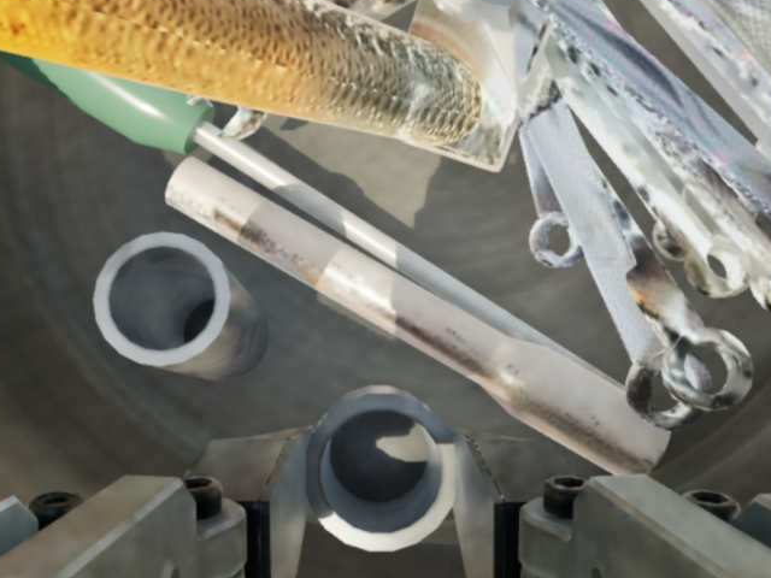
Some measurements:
> how far to strafe and how far to raise or lower to aim at the spanner located at (534, 102)
(A) left by 4 cm / up by 8 cm (B) right by 4 cm / up by 8 cm (C) left by 4 cm / down by 8 cm (D) right by 4 cm / down by 8 cm
(B)
> How far are the tips of the gripper jaws from the rust-stained metal bar located at (535, 397)?
(A) 13 cm (B) 2 cm (C) 4 cm (D) 7 cm
(D)
> How do I reposition the tool tip sideways and up or down so it's aimed at the grey hollow cylinder located at (143, 314)?
(A) right by 5 cm / up by 2 cm (B) left by 5 cm / up by 2 cm (C) right by 5 cm / down by 2 cm (D) left by 5 cm / down by 2 cm
(B)
> What's the approach distance from the fingertips to the spanner located at (534, 102)?
(A) 5 cm (B) 2 cm (C) 11 cm (D) 1 cm
(A)
> please estimate depth for the grey hollow cylinder located at (143, 314)
(A) 29 cm (B) 16 cm
(B)
